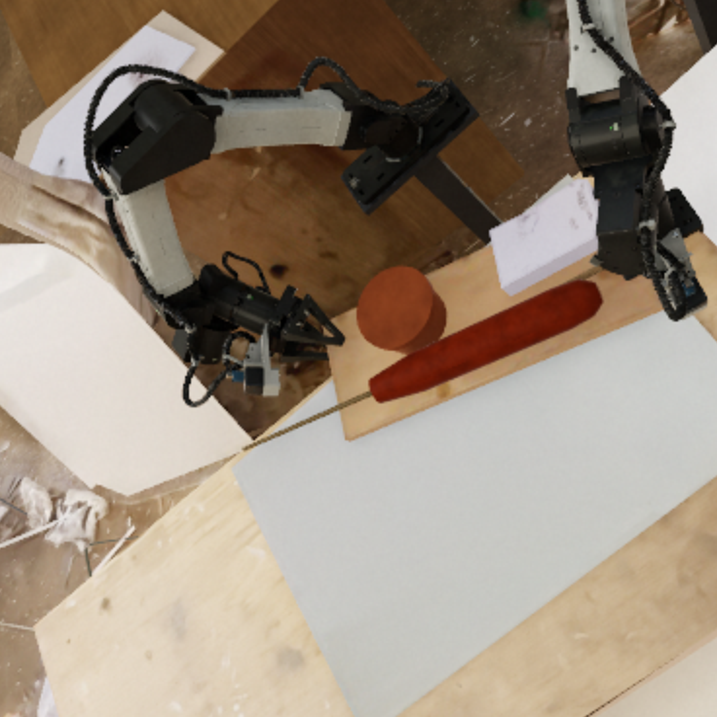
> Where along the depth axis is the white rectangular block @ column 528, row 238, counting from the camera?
117.2 cm
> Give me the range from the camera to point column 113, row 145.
113.9 cm
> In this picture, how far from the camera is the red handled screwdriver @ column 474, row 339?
114.5 cm
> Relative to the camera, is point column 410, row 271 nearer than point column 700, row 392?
Nope
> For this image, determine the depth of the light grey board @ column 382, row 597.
118.2 cm
